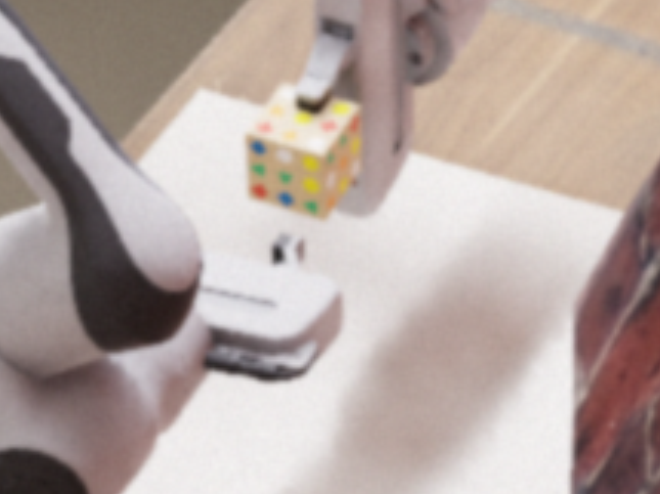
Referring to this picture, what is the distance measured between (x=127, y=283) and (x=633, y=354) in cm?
64.0

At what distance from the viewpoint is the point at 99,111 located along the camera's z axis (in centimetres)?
636.6

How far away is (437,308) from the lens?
15.528 feet

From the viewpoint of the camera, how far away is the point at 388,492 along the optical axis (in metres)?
4.58

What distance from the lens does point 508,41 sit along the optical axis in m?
4.99

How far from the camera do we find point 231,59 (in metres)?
4.97

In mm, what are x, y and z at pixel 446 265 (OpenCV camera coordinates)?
(77, 12, 4769)

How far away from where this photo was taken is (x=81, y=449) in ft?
13.75

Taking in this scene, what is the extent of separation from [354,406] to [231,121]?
1.032 ft

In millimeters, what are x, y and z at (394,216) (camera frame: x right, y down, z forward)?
(43, -20, 4810)

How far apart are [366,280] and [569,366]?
158mm

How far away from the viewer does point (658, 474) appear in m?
3.64

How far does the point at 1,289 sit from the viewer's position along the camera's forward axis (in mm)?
4176

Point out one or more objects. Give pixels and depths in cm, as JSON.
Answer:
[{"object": "cube", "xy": [320, 164], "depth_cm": 446.4}]
